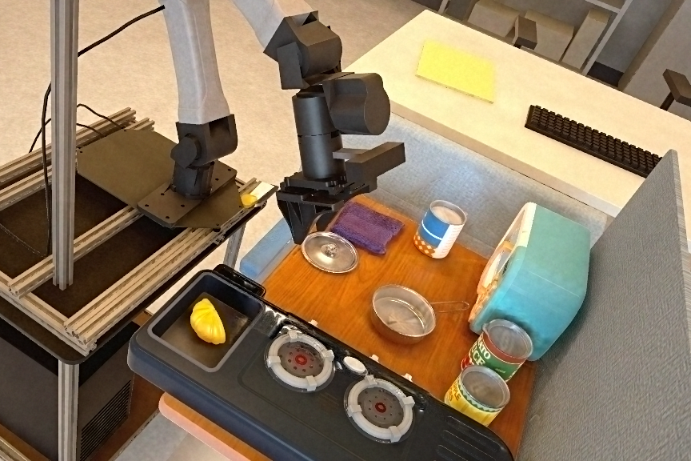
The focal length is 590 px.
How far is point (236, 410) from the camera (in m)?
0.671
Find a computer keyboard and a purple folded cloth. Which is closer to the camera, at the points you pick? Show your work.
Computer keyboard: at (635, 162), depth ≈ 141.5 cm
Purple folded cloth: at (350, 219), depth ≈ 103.8 cm
Compare the depths: 103.8 < 141.5
Answer: purple folded cloth
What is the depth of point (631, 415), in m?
0.550
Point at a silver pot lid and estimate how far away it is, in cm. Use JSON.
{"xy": [321, 244], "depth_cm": 98.3}
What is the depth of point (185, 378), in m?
0.686
